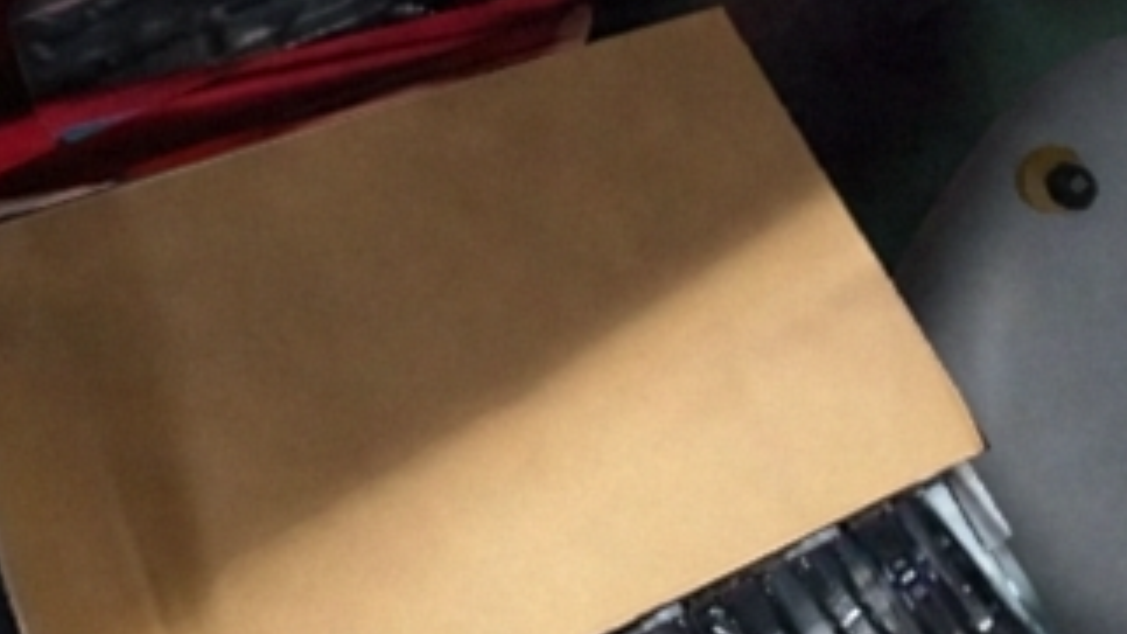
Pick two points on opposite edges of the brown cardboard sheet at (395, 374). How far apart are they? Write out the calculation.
True size: about 49.3 cm
Endpoints: (0, 569), (818, 167)
Size in pixels = sqrt((818 - 0)^2 + (569 - 167)^2) = 911 px
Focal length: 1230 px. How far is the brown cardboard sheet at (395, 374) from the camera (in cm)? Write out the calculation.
Depth = focal length * true size / size in pixels = 1230 * 49.3 / 911 = 66.6 cm
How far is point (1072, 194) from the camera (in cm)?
89.3
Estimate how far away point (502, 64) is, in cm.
83.1
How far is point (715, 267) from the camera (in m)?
0.730
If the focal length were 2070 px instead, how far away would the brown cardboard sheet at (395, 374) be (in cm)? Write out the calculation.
Depth = focal length * true size / size in pixels = 2070 * 49.3 / 911 = 112.0 cm
